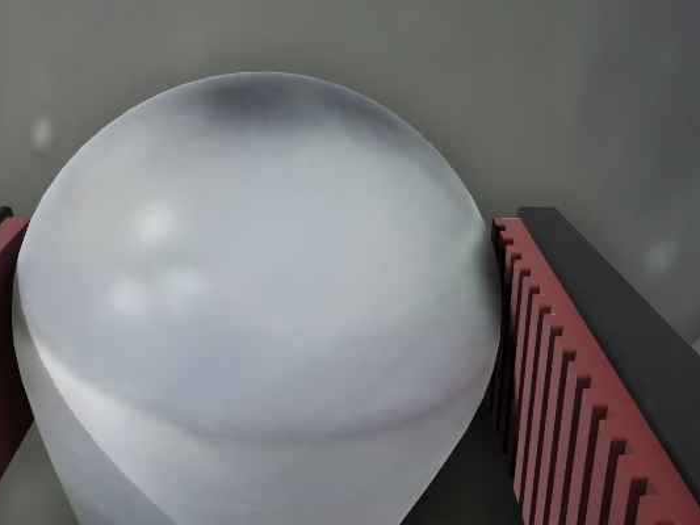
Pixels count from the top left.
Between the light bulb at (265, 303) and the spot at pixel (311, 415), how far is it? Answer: 11 mm.
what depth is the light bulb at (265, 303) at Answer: 72 mm.
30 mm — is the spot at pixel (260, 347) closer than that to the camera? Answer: No.
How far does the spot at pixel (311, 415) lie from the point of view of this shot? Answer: 74 mm.
